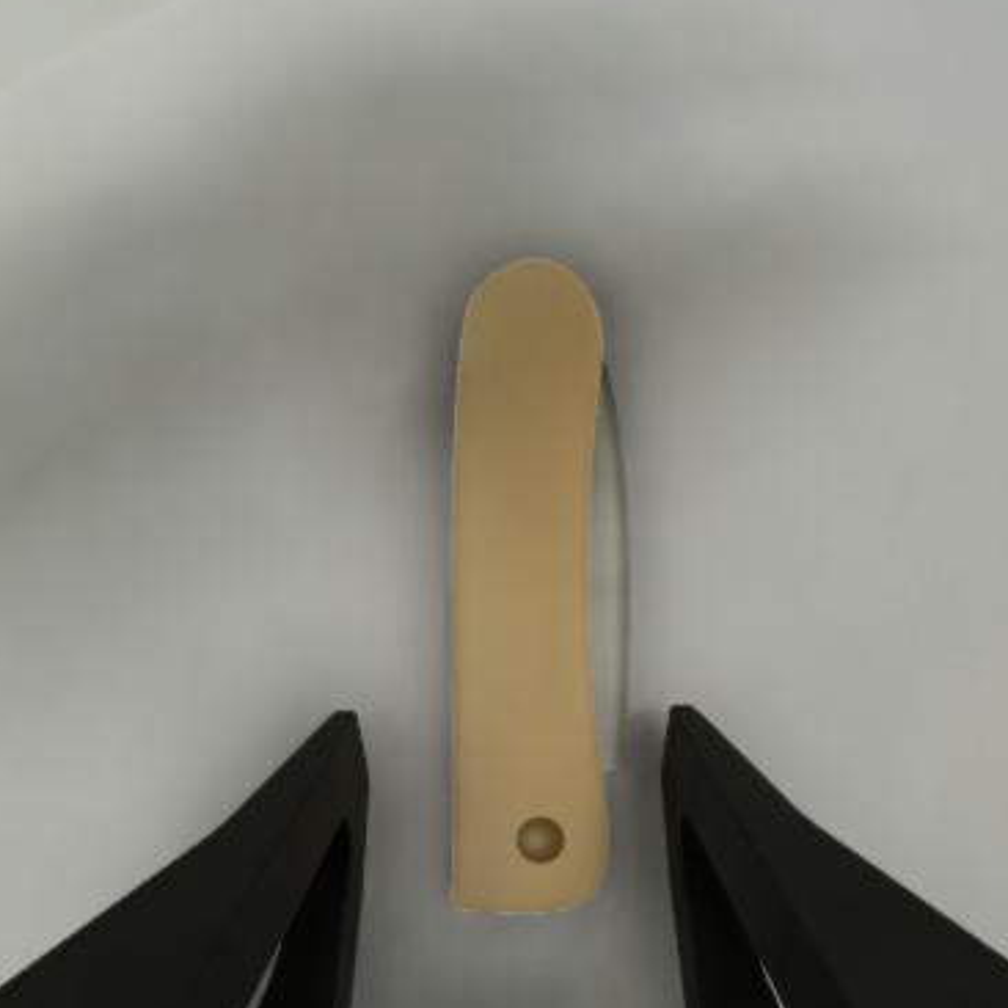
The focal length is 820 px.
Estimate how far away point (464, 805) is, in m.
0.11
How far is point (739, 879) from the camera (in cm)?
7.5
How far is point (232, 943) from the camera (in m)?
0.06
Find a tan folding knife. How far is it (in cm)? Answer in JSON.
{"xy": [543, 546], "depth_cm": 11.6}
